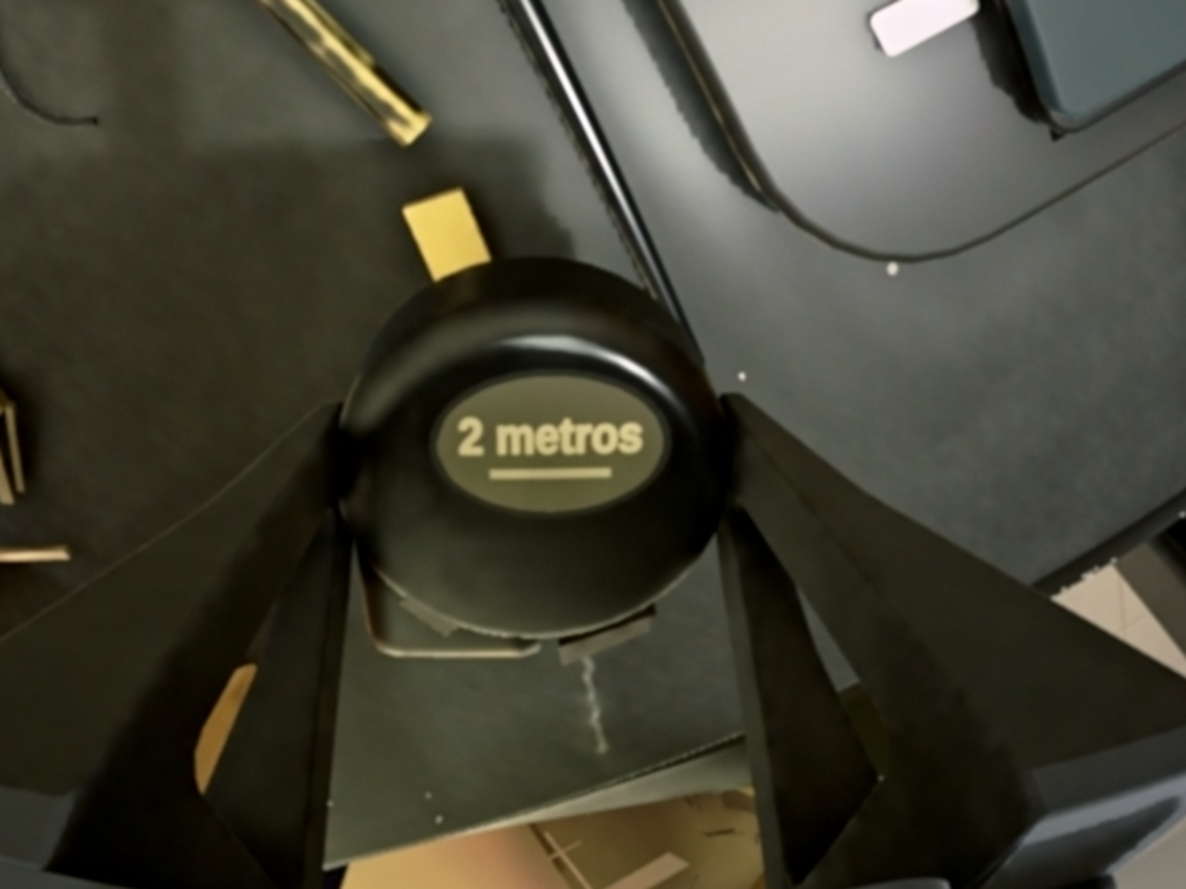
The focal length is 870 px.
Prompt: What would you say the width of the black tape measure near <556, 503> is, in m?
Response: About 0.047m

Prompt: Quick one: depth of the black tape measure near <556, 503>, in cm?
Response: About 10.3cm

